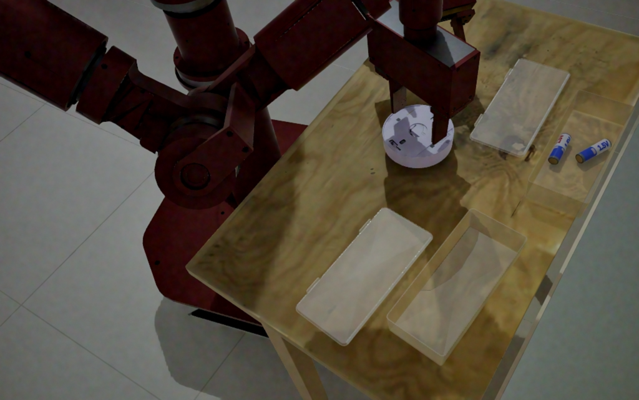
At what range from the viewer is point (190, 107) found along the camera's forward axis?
0.481m

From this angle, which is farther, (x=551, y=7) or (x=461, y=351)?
(x=551, y=7)

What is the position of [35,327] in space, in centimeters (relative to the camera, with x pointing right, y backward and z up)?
(-77.0, -151.5, -34.5)

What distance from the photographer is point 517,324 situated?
2.086ft

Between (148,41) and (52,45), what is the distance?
187.0 centimetres

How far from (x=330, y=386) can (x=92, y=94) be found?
1036 mm

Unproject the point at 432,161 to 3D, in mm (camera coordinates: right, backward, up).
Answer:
(151, -749, 52)

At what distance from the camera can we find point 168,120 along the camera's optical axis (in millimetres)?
485

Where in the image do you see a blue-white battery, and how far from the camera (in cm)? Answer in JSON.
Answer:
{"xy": [590, 150], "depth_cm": 73.8}

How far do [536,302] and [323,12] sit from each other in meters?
1.107

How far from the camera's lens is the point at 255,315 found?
2.244 ft

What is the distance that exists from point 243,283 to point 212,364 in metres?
0.762

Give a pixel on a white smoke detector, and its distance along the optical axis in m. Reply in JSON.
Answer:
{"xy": [434, 151], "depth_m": 0.743}

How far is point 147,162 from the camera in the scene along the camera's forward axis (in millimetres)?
1810

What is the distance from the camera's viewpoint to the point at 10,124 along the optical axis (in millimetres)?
2002

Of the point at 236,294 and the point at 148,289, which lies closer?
the point at 236,294

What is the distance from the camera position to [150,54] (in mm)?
2130

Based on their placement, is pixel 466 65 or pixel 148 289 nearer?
pixel 466 65

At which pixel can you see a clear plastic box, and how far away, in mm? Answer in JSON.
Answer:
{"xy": [475, 270], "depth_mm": 677}

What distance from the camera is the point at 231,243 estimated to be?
0.748m
